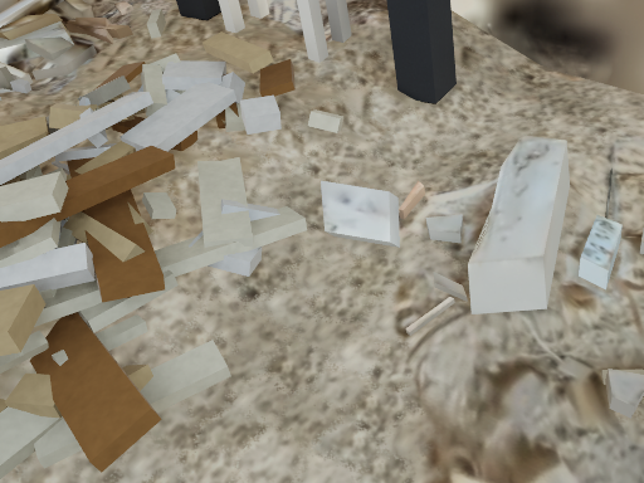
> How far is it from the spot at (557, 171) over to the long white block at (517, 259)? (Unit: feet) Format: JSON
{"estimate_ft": 0.9}
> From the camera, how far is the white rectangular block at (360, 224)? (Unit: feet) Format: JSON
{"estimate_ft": 5.5}
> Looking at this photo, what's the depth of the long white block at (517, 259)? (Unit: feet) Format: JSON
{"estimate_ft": 4.9}
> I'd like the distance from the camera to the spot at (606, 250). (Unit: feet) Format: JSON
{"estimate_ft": 5.1}
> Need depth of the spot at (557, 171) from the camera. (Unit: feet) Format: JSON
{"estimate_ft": 5.4}
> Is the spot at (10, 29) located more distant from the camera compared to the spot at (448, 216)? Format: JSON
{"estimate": true}
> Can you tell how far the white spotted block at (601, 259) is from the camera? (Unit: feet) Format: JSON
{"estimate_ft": 5.1}
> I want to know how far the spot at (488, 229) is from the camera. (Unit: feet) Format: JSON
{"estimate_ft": 5.1}
